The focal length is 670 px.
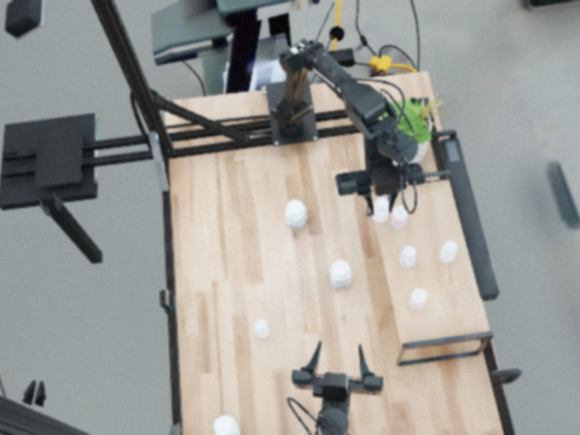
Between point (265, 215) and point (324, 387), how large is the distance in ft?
1.96

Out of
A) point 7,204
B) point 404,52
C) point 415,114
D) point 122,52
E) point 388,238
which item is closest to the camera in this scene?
point 122,52

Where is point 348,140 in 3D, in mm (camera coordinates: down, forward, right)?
(-214, 1878, 163)

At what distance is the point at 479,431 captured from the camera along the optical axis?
1.53m

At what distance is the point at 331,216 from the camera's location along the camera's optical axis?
70.07 inches

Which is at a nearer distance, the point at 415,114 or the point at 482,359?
the point at 482,359

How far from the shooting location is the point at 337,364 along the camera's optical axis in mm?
1611

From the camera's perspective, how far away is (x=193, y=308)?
5.550 feet

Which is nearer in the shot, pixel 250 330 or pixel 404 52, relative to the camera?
pixel 250 330

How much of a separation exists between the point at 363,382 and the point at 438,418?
287mm

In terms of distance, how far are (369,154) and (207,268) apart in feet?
1.87

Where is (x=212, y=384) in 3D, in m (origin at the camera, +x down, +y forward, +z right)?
(0.400, 1.607, -0.186)

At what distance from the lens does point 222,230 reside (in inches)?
70.13

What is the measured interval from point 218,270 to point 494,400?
0.74 meters

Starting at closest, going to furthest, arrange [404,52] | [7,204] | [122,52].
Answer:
[122,52] < [7,204] < [404,52]

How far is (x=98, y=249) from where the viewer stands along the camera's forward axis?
2.55 meters

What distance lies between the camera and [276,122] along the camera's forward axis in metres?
1.89

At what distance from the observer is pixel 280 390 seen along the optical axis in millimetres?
1592

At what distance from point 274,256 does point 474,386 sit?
1.889 ft

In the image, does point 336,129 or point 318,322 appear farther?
point 336,129

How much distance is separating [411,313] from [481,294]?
0.820 feet

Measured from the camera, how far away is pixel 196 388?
1.60 metres

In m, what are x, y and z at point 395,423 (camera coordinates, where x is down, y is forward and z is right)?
(0.472, 1.546, 0.242)
